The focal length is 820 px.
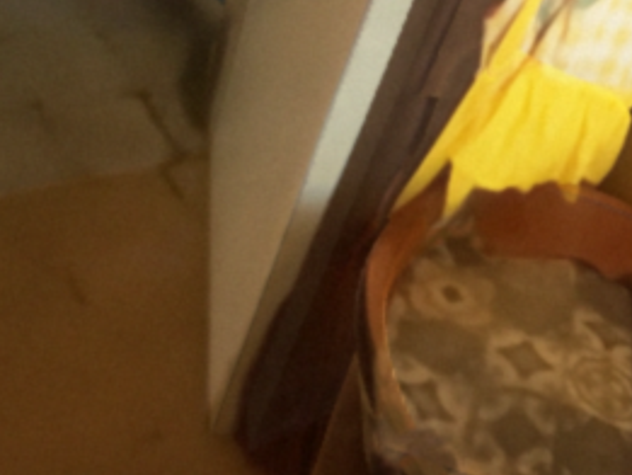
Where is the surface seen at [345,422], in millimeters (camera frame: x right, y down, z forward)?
(28, 181, 800)

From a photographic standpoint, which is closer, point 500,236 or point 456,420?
point 456,420

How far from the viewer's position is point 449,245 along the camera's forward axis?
853 millimetres

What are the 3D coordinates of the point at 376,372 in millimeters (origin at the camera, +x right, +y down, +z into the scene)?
(49, 110, 666)

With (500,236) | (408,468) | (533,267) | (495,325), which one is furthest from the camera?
(500,236)

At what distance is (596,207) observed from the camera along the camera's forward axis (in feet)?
2.868

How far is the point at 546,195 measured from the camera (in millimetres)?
866

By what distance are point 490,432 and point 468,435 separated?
2.1 centimetres

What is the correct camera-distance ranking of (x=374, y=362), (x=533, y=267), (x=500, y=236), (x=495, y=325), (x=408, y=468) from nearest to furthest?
(x=408, y=468)
(x=374, y=362)
(x=495, y=325)
(x=533, y=267)
(x=500, y=236)

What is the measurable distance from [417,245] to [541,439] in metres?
0.236

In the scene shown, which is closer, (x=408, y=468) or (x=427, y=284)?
(x=408, y=468)

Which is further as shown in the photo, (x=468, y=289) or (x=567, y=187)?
(x=567, y=187)

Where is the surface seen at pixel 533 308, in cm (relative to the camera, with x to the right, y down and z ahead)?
(21.2, 7.0, 78.1)

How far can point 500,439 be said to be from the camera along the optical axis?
65.3 centimetres

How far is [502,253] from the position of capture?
91.2 cm

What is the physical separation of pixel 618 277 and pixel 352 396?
35.8 centimetres

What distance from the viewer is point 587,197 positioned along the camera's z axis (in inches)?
34.33

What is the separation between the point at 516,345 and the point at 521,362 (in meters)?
0.021

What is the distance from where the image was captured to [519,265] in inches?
32.50

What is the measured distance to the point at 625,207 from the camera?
0.879 meters

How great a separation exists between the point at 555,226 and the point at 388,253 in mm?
247

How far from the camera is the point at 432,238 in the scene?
2.737 feet

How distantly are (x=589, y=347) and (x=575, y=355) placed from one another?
0.024 meters
